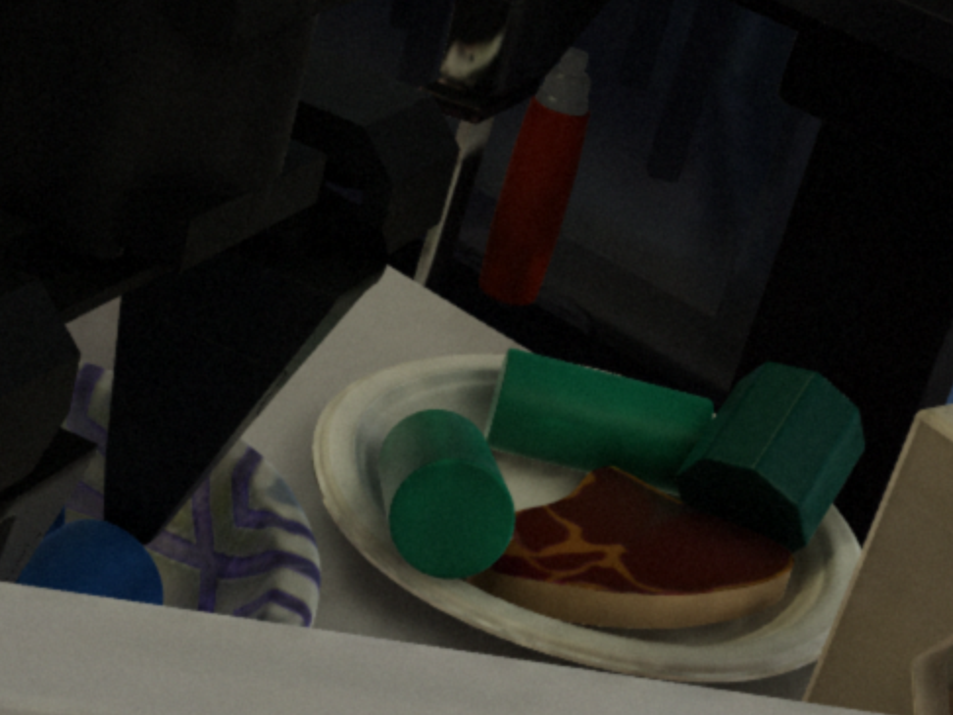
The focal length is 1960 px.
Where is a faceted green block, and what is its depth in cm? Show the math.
Pixel: (802, 445)
Edges: (734, 522), (821, 376)
Apparent span = sqrt((821 - 734)^2 + (522 - 376)^2) = 170 px
Physical span ≈ 4.7 cm
Distance = focal length * physical span / apparent span = 1960 * 4.7 / 170 = 54.2 cm
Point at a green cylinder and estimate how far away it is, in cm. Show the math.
Pixel: (450, 502)
Edges: (388, 519), (499, 468)
Apparent span = sqrt((499 - 388)^2 + (519 - 468)^2) = 122 px
Physical span ≈ 2.9 cm
Distance = focal length * physical span / apparent span = 1960 * 2.9 / 122 = 46.6 cm
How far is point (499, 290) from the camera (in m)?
0.716
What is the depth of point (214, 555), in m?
0.432
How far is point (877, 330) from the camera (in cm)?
68.2
